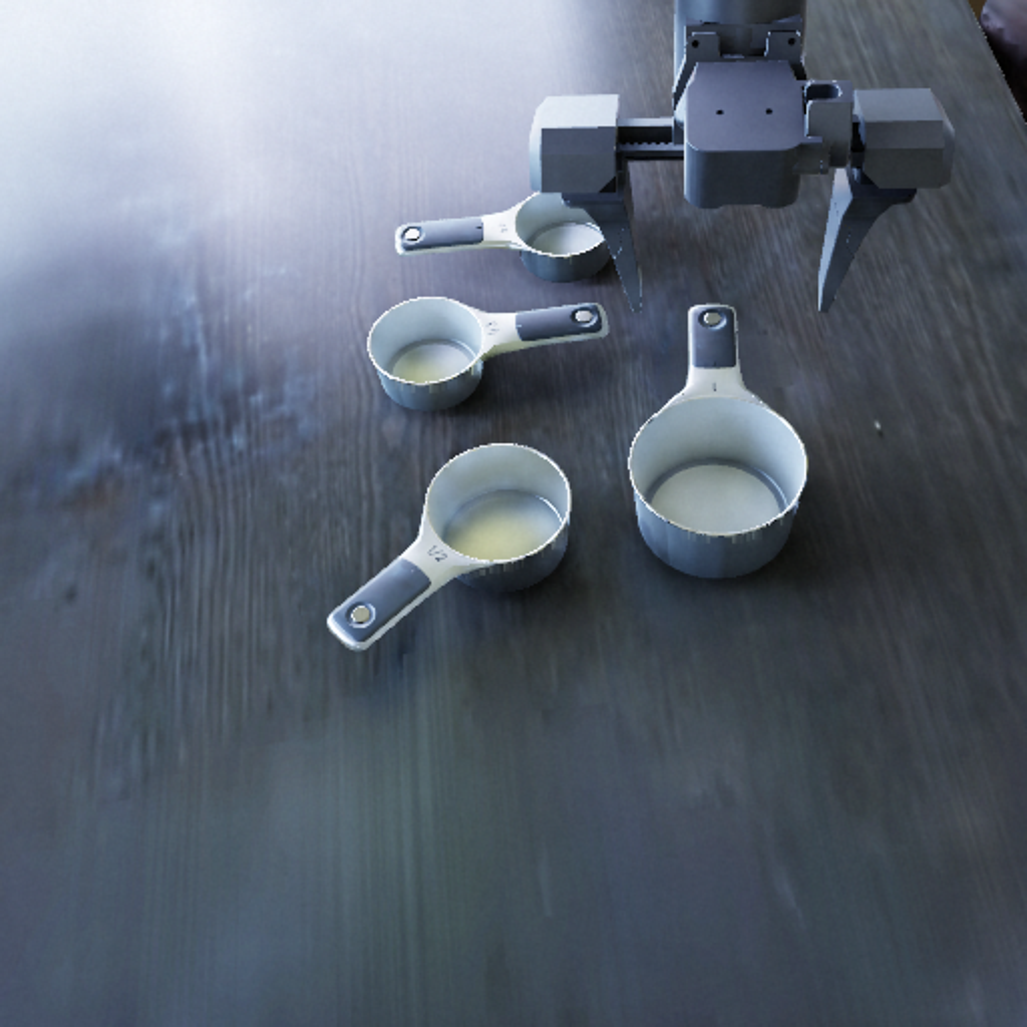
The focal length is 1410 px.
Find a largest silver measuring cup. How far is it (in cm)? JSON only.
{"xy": [739, 502], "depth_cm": 73.2}
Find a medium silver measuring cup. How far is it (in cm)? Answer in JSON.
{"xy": [492, 506], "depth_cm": 74.2}
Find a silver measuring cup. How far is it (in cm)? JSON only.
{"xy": [550, 237], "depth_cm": 85.8}
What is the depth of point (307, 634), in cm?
70.6
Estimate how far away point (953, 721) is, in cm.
65.2
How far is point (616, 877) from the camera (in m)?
0.621
